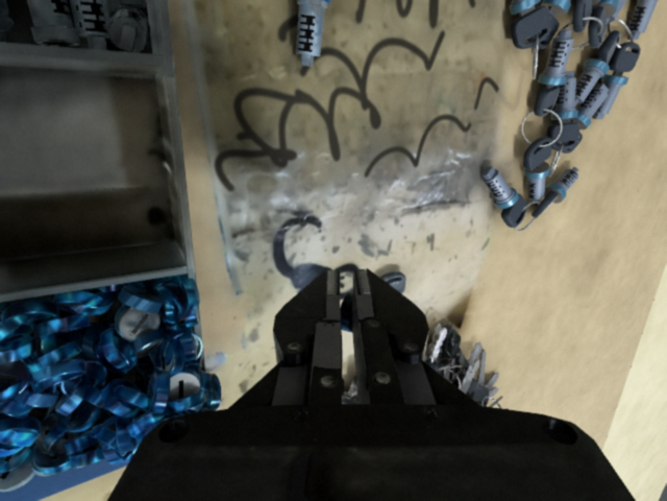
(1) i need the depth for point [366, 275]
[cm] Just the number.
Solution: 15.6
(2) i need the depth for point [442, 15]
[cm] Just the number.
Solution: 22.6
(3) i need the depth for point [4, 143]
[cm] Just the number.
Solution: 15.4
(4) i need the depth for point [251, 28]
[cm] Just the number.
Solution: 18.3
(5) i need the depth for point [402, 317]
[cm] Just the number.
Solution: 12.7
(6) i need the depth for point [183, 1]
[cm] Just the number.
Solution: 16.7
